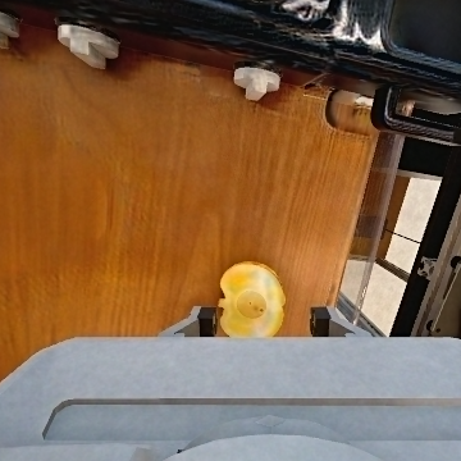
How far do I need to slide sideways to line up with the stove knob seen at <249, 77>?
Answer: 0.009 m to the left
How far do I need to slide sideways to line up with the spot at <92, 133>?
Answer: 0.108 m to the left
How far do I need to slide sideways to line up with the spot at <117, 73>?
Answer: 0.090 m to the left
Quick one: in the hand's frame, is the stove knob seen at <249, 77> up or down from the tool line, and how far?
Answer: 0.145 m up
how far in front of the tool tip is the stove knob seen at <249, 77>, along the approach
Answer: about 0.010 m
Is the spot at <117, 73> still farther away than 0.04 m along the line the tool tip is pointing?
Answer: no
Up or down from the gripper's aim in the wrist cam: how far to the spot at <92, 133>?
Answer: 0.115 m up
